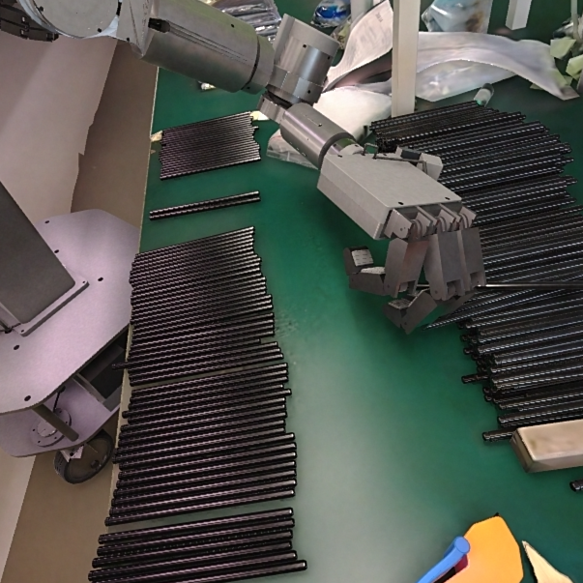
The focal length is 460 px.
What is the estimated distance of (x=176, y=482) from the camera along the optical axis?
1.409 feet

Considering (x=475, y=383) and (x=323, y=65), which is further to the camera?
(x=323, y=65)

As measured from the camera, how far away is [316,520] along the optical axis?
1.306 ft

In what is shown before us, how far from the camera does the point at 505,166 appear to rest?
557 millimetres

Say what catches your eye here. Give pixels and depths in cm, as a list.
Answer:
- curved white sheet [473,56]: 76.8 cm
- dark grey rod [559,284]: 44.8 cm

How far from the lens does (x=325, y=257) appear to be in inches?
23.78

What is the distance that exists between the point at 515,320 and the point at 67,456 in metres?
1.02

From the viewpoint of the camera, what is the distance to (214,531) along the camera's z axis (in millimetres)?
397

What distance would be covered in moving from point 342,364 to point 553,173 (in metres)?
0.37

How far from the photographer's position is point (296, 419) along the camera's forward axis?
462 mm

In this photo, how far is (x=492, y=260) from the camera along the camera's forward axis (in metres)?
0.48

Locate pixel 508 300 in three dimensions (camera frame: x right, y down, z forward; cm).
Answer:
(21.9, 0.9, 46.1)

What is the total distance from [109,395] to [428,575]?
33.65 inches

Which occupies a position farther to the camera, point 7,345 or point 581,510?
point 7,345

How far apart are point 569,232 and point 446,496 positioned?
310 millimetres

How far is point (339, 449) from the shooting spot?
43.5 centimetres

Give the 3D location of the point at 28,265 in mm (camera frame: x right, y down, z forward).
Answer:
(-533, -53, 935)

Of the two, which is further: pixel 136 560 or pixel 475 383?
pixel 475 383
